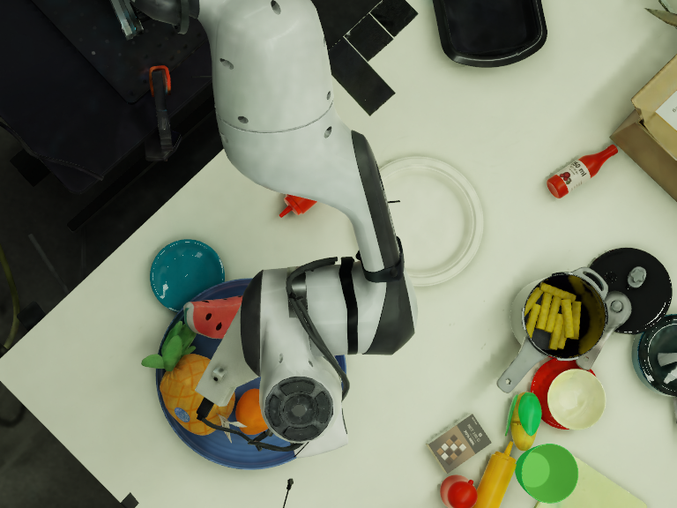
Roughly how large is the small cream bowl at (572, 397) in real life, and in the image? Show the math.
Physical size ≈ 8.0 cm
Edges: (555, 377), (597, 420)
Size in the image = √((597 - 555)² + (420 - 377)²) = 60 px
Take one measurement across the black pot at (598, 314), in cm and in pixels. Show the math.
Physical size ≈ 11.4 cm
Edges: (527, 285), (564, 360)
Size in the image = √((564 - 527)² + (360 - 285)²) = 84 px
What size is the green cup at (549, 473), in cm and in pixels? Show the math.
Physical size ≈ 8.0 cm
Edges: (526, 450), (570, 494)
Size in the image = √((570 - 526)² + (494 - 450)²) = 62 px
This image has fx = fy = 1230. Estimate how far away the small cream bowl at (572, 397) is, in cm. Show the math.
Depth = focal length · physical size / size in the image = 1230 · 8.0 / 60 = 164.0 cm
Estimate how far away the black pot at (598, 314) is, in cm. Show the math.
Depth = focal length · physical size / size in the image = 1230 · 11.4 / 84 = 166.9 cm
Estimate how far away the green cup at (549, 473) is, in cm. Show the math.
Depth = focal length · physical size / size in the image = 1230 · 8.0 / 62 = 158.7 cm
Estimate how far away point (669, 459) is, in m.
1.709
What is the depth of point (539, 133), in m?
1.739
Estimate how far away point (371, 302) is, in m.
1.245
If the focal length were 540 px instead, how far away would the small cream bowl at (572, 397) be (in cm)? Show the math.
Depth = focal length · physical size / size in the image = 540 · 8.0 / 60 = 72.0 cm
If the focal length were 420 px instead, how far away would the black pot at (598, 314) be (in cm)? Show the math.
Depth = focal length · physical size / size in the image = 420 · 11.4 / 84 = 57.0 cm
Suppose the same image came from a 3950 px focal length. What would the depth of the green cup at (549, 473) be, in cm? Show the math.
Depth = focal length · physical size / size in the image = 3950 · 8.0 / 62 = 509.7 cm
